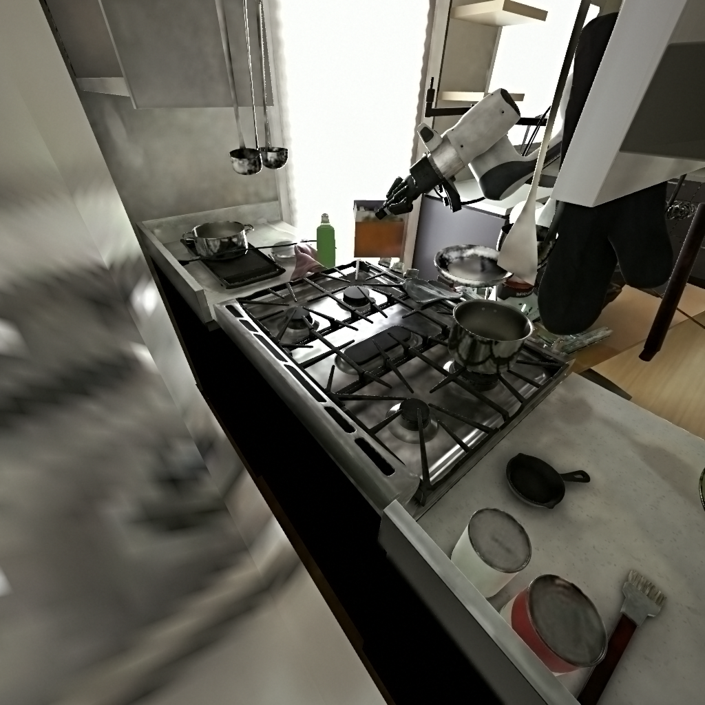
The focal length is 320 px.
### The white can seen at (483,554) — depth? Tell me briefly.
Measured from the camera, the white can seen at (483,554) is 0.386 m away.

### Checking: how far is the beige utensil seen at (518,255) from my camera right now? Tell me briefly.
The beige utensil seen at (518,255) lies at roughly 0.281 m from the camera.

### camera to point (432,8) longer than camera to the orange box seen at (379,237)?
Yes

### From where the camera is, is point (180,243) the more distant one compared to point (325,573)?
Yes

### how far away is point (648,27) from the camera in this shot
Tell me briefly.
The distance between the lens and point (648,27) is 0.105 m.

### How far does point (370,226) lie from the point of view of this shot? Tell me briefly.
Point (370,226) has a depth from the camera of 0.860 m.

### How far away does point (458,198) sit from the point where this was shot? Tell me briefly.
The estimated depth of point (458,198) from the camera is 0.754 m.

### distance camera point (593,219)
Tell me briefly.
The estimated depth of point (593,219) from the camera is 0.345 m.

